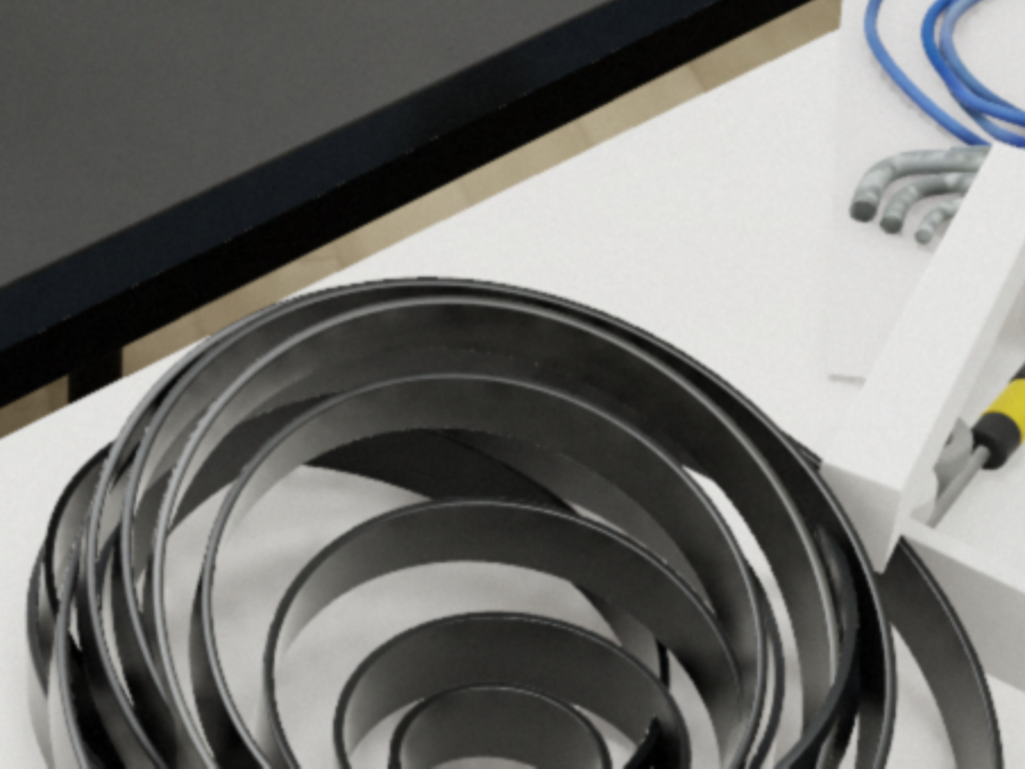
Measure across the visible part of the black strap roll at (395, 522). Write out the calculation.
Physical size ≈ 21.9 cm
Edges: (47, 522), (852, 522)
Size in the image = 852 - 47 = 805 px
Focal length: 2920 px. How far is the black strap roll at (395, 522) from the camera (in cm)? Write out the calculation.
Distance from the camera = focal length * physical size / size in the image = 2920 * 21.9 / 805 = 79.4 cm
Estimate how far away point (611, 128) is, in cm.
238.9
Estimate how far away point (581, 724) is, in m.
0.744
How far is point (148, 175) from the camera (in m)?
0.958
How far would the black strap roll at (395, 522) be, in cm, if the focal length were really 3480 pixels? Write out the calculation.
Distance from the camera = focal length * physical size / size in the image = 3480 * 21.9 / 805 = 94.7 cm
